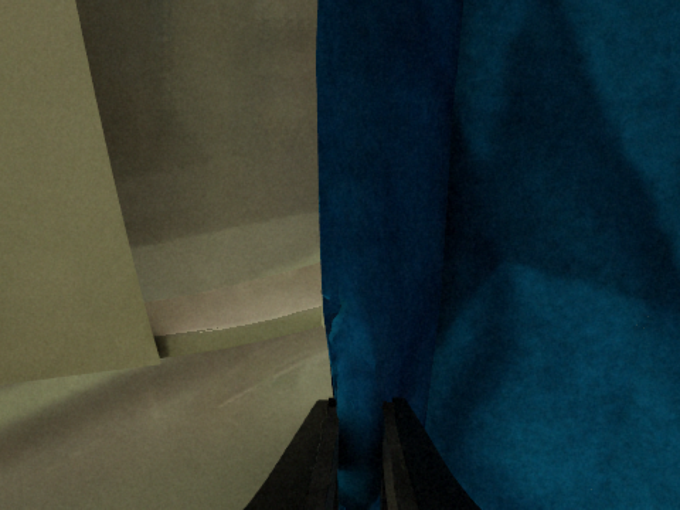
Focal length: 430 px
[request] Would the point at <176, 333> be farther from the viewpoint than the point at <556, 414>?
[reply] Yep.
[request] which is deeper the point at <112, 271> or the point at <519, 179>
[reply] The point at <112, 271>.
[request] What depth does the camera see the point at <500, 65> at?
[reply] 12.2 centimetres.
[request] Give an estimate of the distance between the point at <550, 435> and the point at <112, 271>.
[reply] 24.7 centimetres.
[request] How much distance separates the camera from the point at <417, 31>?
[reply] 10.9 centimetres.
